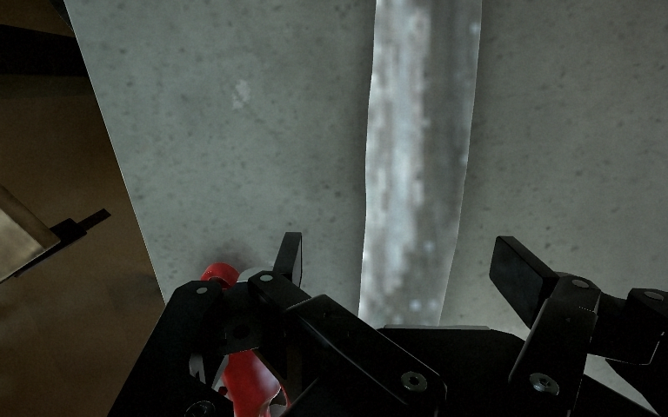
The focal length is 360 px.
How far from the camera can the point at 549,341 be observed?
82 millimetres

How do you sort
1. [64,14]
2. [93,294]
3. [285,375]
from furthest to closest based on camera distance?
[93,294] → [64,14] → [285,375]

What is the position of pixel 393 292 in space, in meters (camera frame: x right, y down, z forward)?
(0.028, 0.039, 0.167)

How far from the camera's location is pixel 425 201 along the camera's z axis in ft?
0.487

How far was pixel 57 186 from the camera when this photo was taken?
115.8 cm

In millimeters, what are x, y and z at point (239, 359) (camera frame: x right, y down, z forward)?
(-56, 90, 212)

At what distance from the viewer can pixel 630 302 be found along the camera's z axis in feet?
0.358

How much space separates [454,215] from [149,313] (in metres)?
1.431

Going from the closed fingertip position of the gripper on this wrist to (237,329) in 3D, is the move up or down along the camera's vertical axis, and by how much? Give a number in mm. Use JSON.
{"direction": "down", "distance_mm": 22}

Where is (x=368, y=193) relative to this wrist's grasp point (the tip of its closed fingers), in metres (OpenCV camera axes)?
(-0.011, -0.023, 0.004)

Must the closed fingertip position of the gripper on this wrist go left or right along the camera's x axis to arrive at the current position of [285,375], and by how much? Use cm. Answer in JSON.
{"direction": "left", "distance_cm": 4.2}

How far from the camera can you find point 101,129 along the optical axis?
109.6 centimetres

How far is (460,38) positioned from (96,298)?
1.533 metres

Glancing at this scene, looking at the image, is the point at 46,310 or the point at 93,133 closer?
the point at 93,133

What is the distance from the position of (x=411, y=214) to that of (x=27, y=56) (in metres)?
0.749

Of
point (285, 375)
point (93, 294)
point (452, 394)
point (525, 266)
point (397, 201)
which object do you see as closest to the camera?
point (452, 394)

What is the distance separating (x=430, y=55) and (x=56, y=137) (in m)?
1.332

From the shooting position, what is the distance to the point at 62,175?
3.757 feet

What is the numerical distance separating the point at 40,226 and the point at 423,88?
0.479 m

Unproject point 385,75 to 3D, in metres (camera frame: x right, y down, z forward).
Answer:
(0.021, -0.055, 0.146)

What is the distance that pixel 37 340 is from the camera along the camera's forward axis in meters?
1.369

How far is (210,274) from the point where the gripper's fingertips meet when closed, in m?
0.101

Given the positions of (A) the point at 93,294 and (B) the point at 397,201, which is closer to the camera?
(B) the point at 397,201

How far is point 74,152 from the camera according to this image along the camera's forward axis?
3.675ft

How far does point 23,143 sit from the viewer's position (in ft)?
3.649

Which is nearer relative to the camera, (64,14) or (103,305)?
(64,14)

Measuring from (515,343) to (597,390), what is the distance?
0.018 meters
